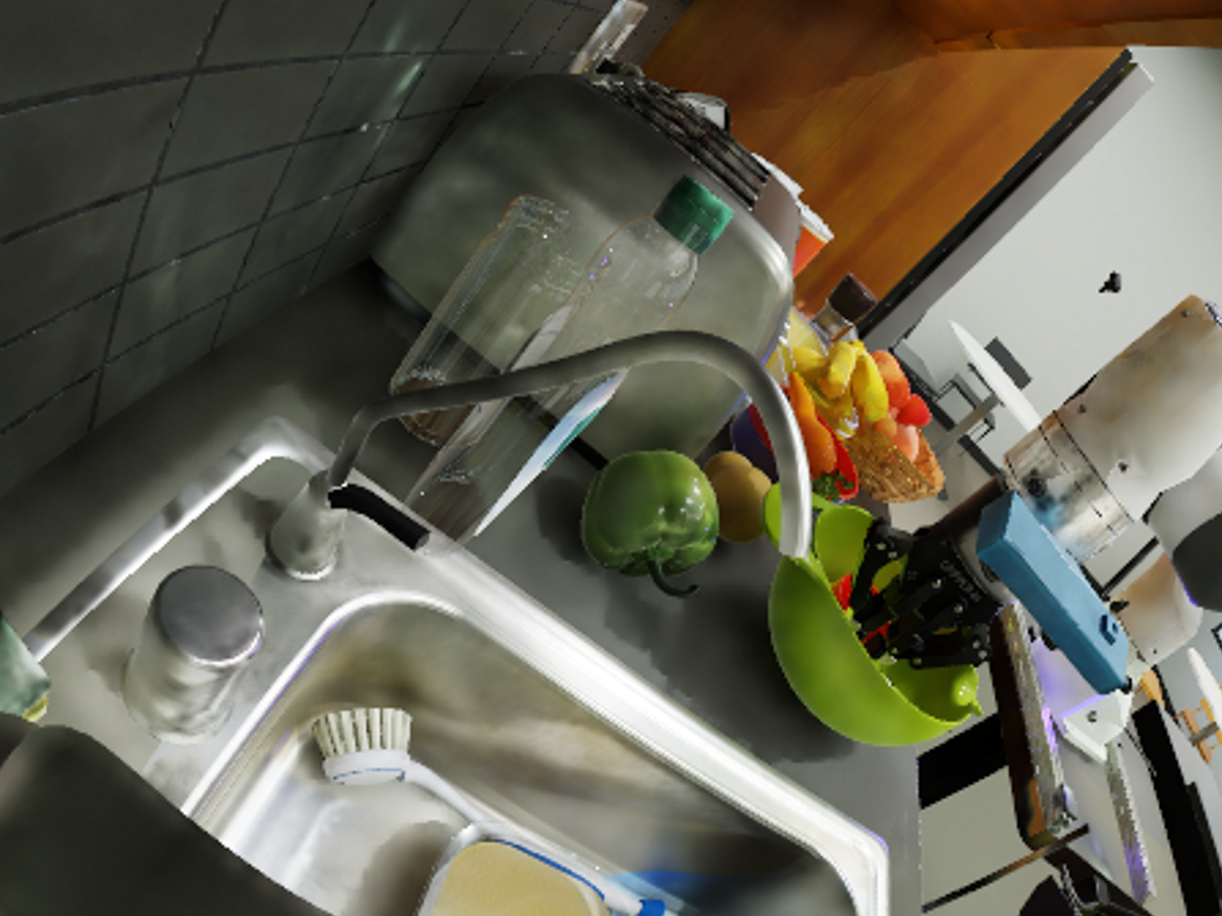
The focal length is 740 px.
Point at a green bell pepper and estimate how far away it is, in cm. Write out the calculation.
Position in the image: (643, 537)
Edge pixels: (588, 495), (715, 538)
Size in the image = sqrt((715 - 588)^2 + (538 - 495)^2) = 134 px
True size: about 8.3 cm
Distance from the camera = focal length * true size / size in the image = 740 * 8.3 / 134 = 45.8 cm
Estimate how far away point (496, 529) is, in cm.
44.3
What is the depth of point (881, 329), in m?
1.660
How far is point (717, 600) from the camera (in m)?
0.533
